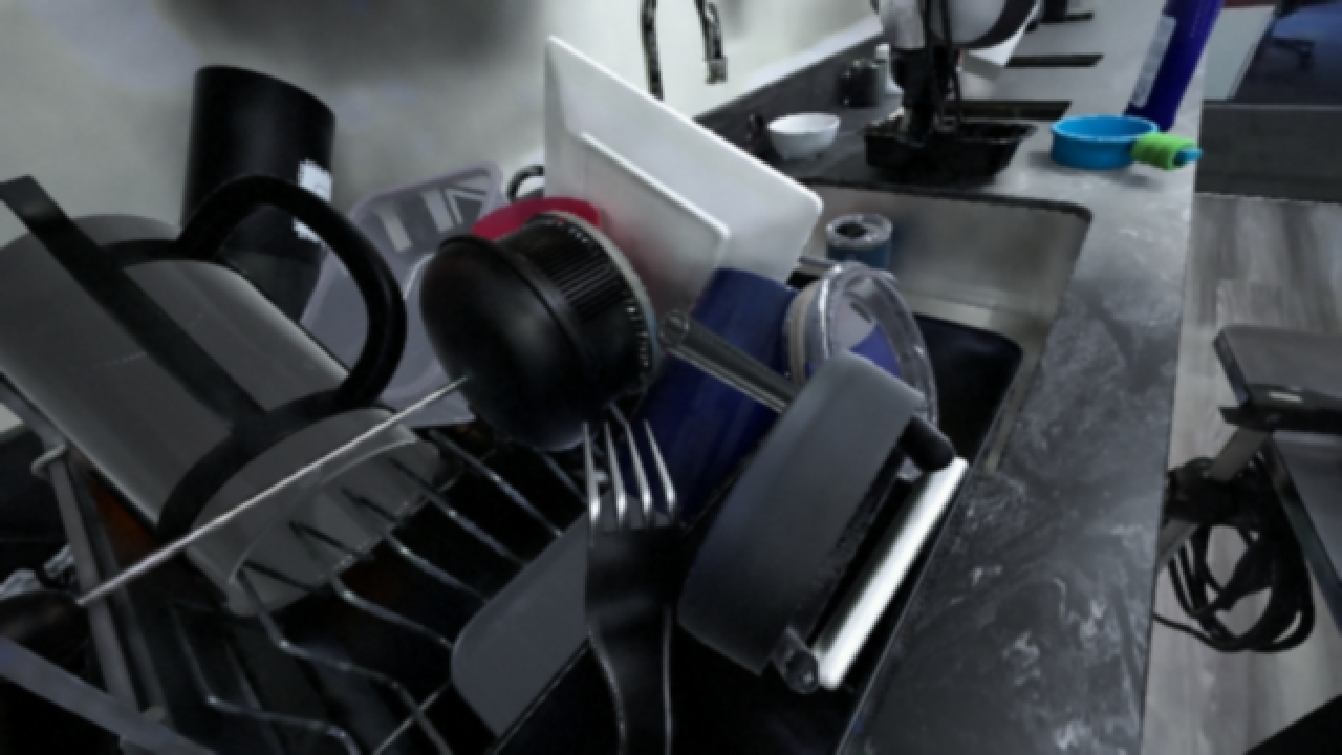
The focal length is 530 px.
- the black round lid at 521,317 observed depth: 18.8cm
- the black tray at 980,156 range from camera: 70.2cm
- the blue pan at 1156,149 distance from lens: 64.1cm
